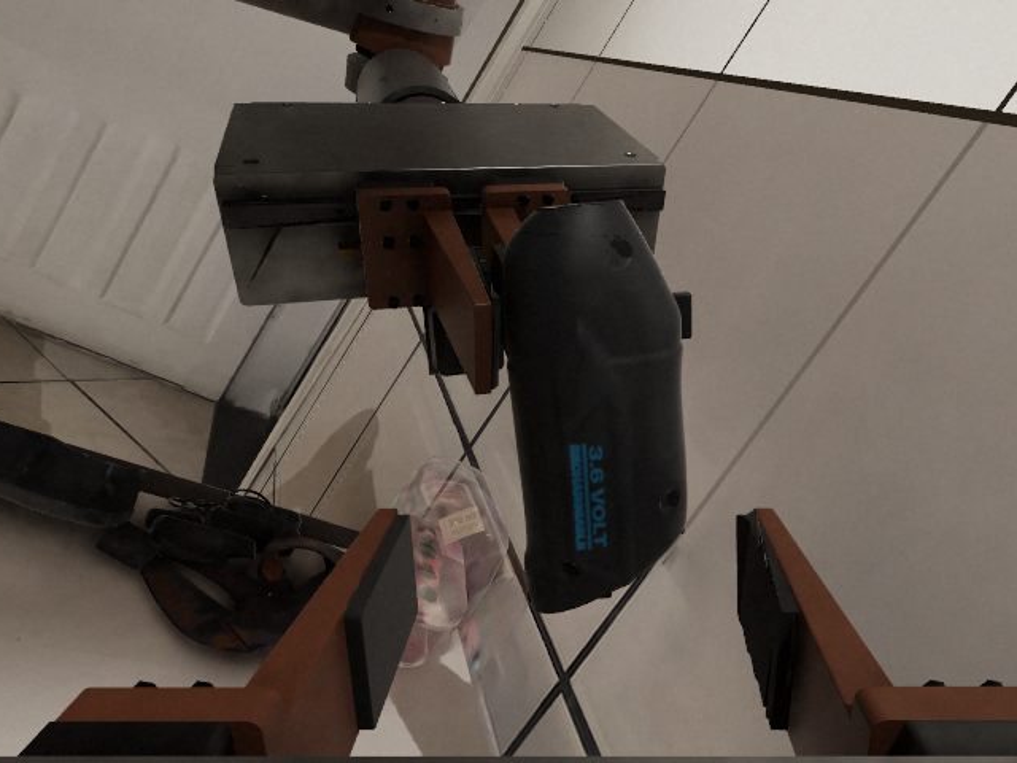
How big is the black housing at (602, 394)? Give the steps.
Real size ~ 10.1 cm
Opposite edges: (591, 202), (614, 591)
Size in the image = sqrt((614 - 591)**2 + (591 - 202)**2) = 390 px
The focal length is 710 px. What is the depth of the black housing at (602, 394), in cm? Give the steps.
Depth = focal length * real size / size in the image = 710 * 10.1 / 390 = 18.4 cm
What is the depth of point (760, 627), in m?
0.138
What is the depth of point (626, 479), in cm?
17.8
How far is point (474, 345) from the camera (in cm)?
17.6
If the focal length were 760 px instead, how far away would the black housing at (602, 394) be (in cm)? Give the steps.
Depth = focal length * real size / size in the image = 760 * 10.1 / 390 = 19.7 cm
